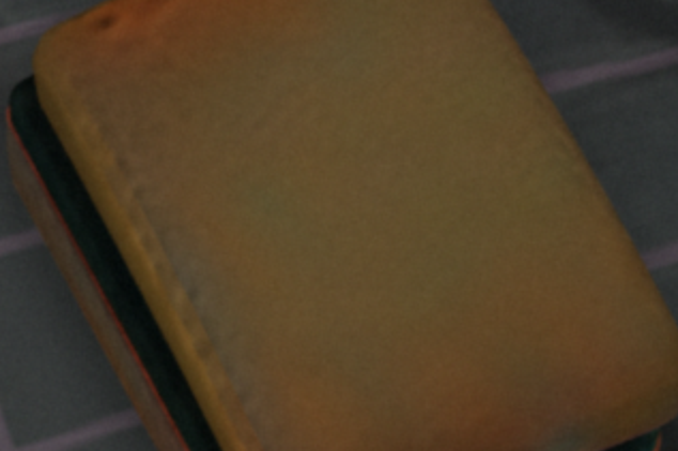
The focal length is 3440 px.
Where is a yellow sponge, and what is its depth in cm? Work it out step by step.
Pixel: (433, 285)
Edge pixels: (160, 328), (562, 119)
Apparent size = √((562 − 160)² + (328 − 119)²) = 453 px
Actual size ≈ 6.9 cm
Depth = focal length × actual size ÷ apparent size = 3440 × 6.9 ÷ 453 = 52.4 cm
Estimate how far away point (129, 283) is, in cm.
54.2
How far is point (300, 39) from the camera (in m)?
0.531
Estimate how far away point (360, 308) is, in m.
0.509
